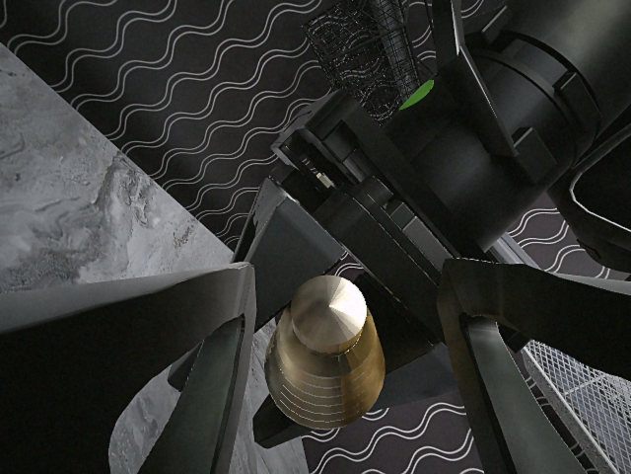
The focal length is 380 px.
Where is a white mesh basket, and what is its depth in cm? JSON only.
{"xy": [548, 391], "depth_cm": 39.1}
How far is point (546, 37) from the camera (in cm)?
10.9
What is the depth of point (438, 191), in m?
0.109
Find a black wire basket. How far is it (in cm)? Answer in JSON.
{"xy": [331, 6], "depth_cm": 45.5}
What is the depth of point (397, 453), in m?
0.502
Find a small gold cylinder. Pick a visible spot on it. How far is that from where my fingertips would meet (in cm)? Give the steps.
Where the fingertips would meet: at (346, 291), depth ~ 9.0 cm
Small gold cylinder: at (346, 400), depth ~ 9.6 cm
Forward = object depth - fingertip depth = 9.6 - 9.0 = 0.6 cm
Right of the fingertips ~ 0.1 cm
Down from the fingertips ~ 2.9 cm
Straight-line distance = sqrt(forward**2 + right**2 + down**2) = sqrt(0.6**2 + 0.1**2 + 2.9**2) = 3.0 cm
